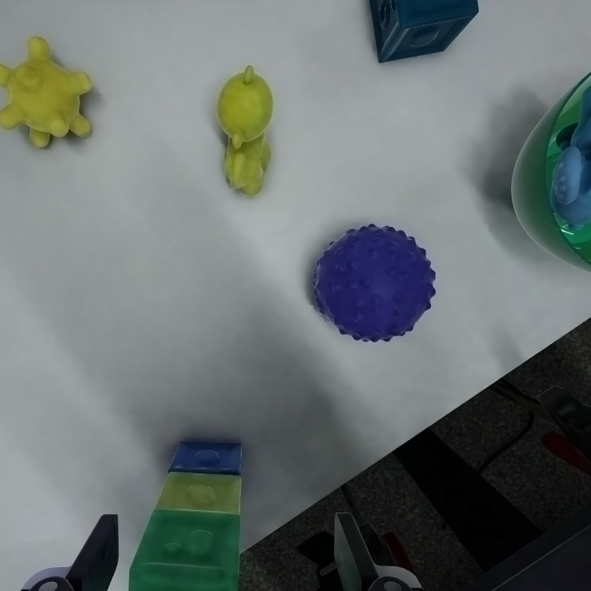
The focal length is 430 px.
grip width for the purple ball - 78 millimeters
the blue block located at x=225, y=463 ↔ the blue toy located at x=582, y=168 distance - 315 millimeters
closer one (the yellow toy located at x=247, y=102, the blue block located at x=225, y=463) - the yellow toy
